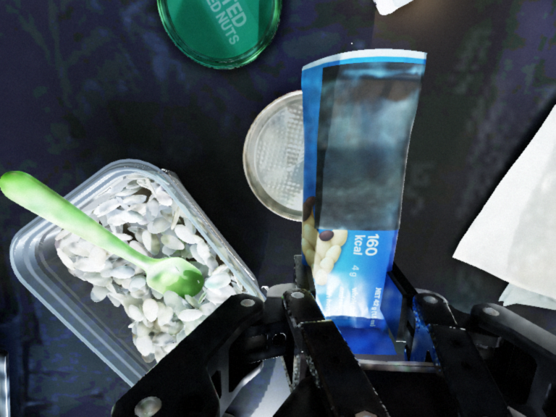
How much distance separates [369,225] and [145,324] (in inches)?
8.78

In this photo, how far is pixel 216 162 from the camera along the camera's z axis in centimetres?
27.9

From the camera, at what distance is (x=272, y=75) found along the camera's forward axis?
254 mm

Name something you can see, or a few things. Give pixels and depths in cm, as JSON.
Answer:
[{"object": "blue snack packet", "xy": [337, 208], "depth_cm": 14.1}, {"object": "tin", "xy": [257, 188], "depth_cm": 22.4}, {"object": "green spoon", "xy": [61, 208], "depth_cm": 21.5}]

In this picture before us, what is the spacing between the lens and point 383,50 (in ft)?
0.407

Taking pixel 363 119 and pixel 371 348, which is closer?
pixel 363 119

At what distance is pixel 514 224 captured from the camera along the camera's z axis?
0.284 m

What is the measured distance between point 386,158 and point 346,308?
0.246 feet

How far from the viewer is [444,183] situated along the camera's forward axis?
0.281 m

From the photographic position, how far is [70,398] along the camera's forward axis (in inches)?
14.86

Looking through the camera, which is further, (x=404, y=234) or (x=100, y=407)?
(x=100, y=407)

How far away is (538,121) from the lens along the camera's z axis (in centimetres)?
26.2

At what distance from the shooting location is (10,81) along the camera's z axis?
0.853 feet

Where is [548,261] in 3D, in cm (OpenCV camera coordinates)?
(23.5, 4.6, 29.0)

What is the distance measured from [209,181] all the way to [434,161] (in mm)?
188

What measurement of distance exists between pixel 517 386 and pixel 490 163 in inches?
8.31

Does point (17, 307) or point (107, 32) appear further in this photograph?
point (17, 307)

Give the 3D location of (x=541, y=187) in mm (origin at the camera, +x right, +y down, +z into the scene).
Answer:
(215, -17, 271)
